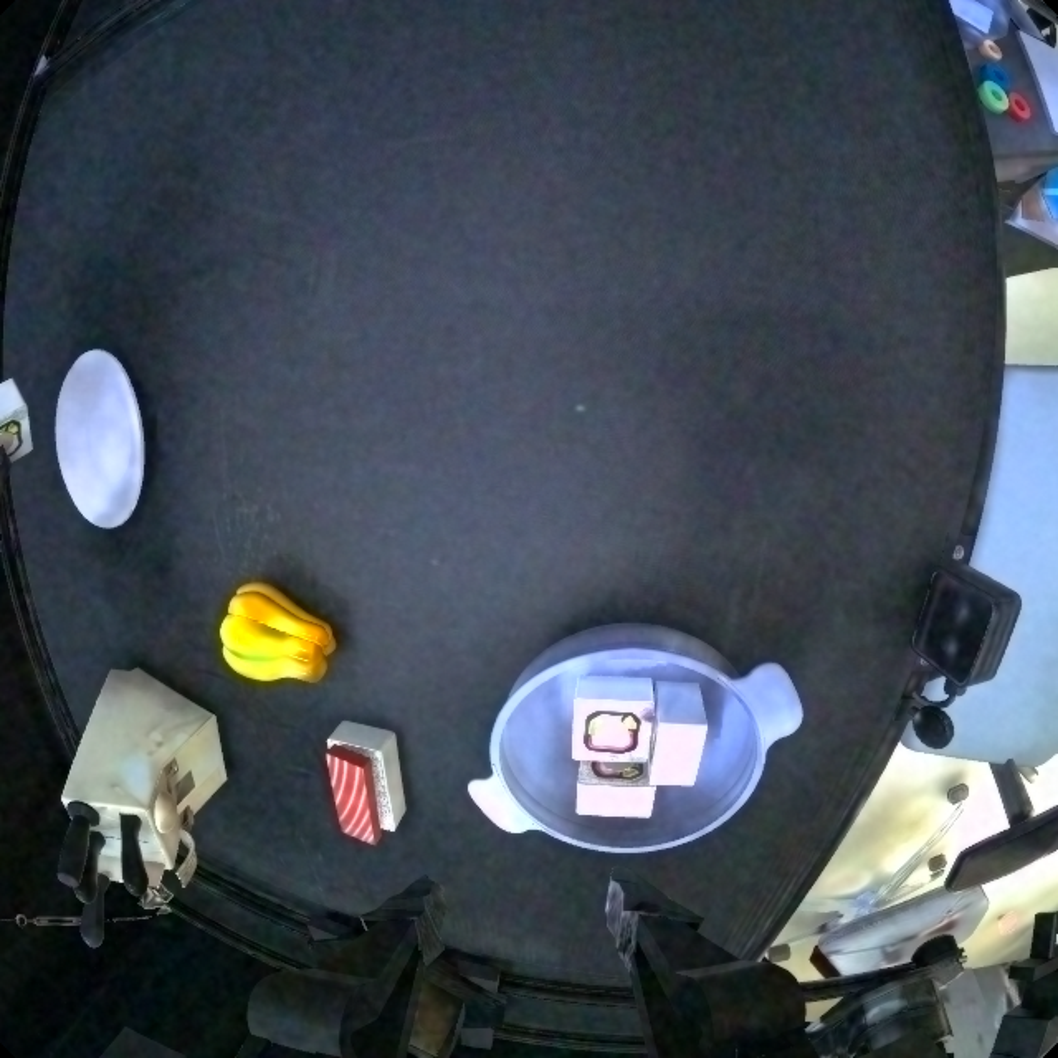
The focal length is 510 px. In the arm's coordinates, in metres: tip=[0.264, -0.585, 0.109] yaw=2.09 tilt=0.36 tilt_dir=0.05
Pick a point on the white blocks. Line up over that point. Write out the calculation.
White blocks: at (604, 797)
Going straight down, the gripper lands at: (569, 685)
Offset right in the picture ≈ 0.022 m
Offset up in the picture ≈ -0.038 m
Picture right, in the arm's axes = (cos(yaw), sin(yaw)) = (cos(2.09), sin(2.09)) = (-0.496, 0.868)
Picture up, in the arm's axes = (-sin(yaw), cos(yaw)) = (-0.868, -0.496)
Move = offset right × picture right + offset up × picture up = 0.022 × (-0.496, 0.868) + (-0.038) × (-0.868, -0.496) = (0.022, 0.038) m
Target = tip + move = (0.264, -0.585) + (0.022, 0.038) = (0.286, -0.547) m
Distance to move = √(0.022² + 0.038²) = 0.044 m
Lined up before moving (within 0.02 m)? 0.044 ≥ 0.02, so no
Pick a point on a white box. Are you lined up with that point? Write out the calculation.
White box: at (139, 756)
Going straight down, the gripper lands at: (569, 685)
Offset right in the picture ≈ -0.266 m
Offset up in the picture ≈ -0.066 m
Picture right, in the arm's axes = (cos(yaw), sin(yaw)) = (cos(2.09), sin(2.09)) = (-0.496, 0.868)
Picture up, in the arm's axes = (-sin(yaw), cos(yaw)) = (-0.868, -0.496)
Move = offset right × picture right + offset up × picture up = -0.266 × (-0.496, 0.868) + (-0.066) × (-0.868, -0.496) = (0.189, -0.198) m
Target = tip + move = (0.264, -0.585) + (0.189, -0.198) = (0.453, -0.783) m
Distance to move = √(0.189² + (-0.198)²) = 0.274 m
Lined up (within 0.02 m)? 0.274 ≥ 0.02, so no
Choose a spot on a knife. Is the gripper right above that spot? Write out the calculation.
Knife: at (134, 865)
Going straight down, the gripper lands at: (569, 685)
Offset right in the picture ≈ -0.215 m
Offset up in the picture ≈ -0.081 m
Picture right, in the arm's axes = (cos(yaw), sin(yaw)) = (cos(2.09), sin(2.09)) = (-0.496, 0.868)
Picture up, in the arm's axes = (-sin(yaw), cos(yaw)) = (-0.868, -0.496)
Move = offset right × picture right + offset up × picture up = -0.215 × (-0.496, 0.868) + (-0.081) × (-0.868, -0.496) = (0.177, -0.146) m
Target = tip + move = (0.264, -0.585) + (0.177, -0.146) = (0.441, -0.731) m
Distance to move = √(0.177² + (-0.146)²) = 0.229 m
Lined up (within 0.02 m)? 0.229 ≥ 0.02, so no
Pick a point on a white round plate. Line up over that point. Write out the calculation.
White round plate: at (103, 402)
Going straight down, the gripper lands at: (569, 685)
Offset right in the picture ≈ -0.317 m
Offset up in the picture ≈ 0.156 m
Picture right, in the arm's axes = (cos(yaw), sin(yaw)) = (cos(2.09), sin(2.09)) = (-0.496, 0.868)
Picture up, in the arm's axes = (-sin(yaw), cos(yaw)) = (-0.868, -0.496)
Move = offset right × picture right + offset up × picture up = -0.317 × (-0.496, 0.868) + 0.156 × (-0.868, -0.496) = (0.022, -0.353) m
Target = tip + move = (0.264, -0.585) + (0.022, -0.353) = (0.286, -0.938) m
Distance to move = √(0.022² + (-0.353)²) = 0.354 m
Lined up before moving (within 0.02 m)? 0.354 ≥ 0.02, so no
